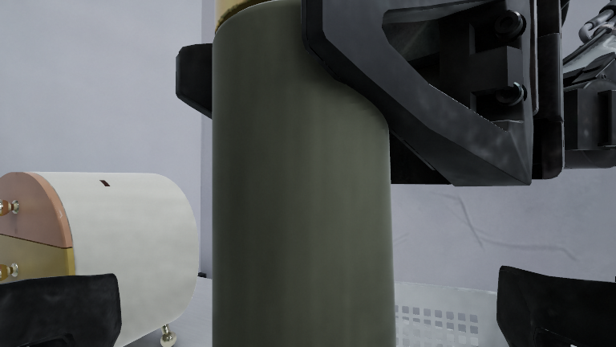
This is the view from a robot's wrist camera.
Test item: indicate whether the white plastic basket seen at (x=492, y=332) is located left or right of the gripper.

Right.

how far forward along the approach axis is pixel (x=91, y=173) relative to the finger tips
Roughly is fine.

Around 31 centimeters.

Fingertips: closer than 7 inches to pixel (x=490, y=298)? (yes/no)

No.

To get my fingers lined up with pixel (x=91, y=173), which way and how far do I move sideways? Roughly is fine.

Left by 28 centimeters.

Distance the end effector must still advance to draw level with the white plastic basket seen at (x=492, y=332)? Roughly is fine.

Around 26 centimeters.

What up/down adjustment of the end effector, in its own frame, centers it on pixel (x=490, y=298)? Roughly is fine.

Down by 15 centimeters.

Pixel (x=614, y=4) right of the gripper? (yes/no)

Yes.

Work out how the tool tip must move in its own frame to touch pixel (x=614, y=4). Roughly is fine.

Right by 25 centimeters, up by 15 centimeters, forward by 19 centimeters.

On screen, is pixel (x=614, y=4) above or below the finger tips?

Above.

